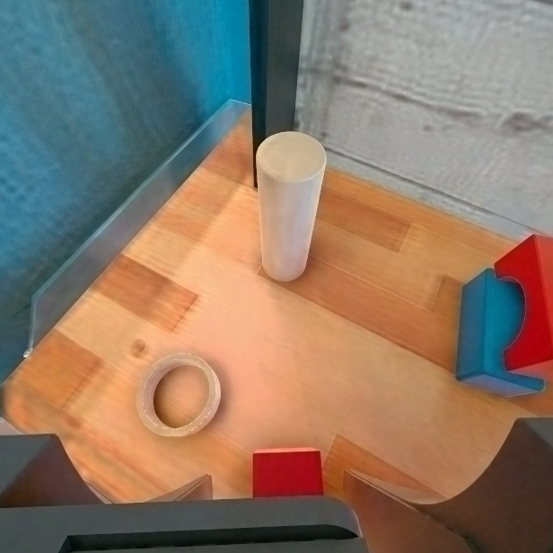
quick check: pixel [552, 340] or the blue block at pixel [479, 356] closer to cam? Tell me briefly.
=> Pixel [552, 340] is nearer.
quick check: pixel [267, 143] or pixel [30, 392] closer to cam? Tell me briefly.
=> Pixel [267, 143] is nearer.
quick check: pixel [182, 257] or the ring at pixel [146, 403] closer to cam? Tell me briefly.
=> The ring at pixel [146, 403] is nearer.
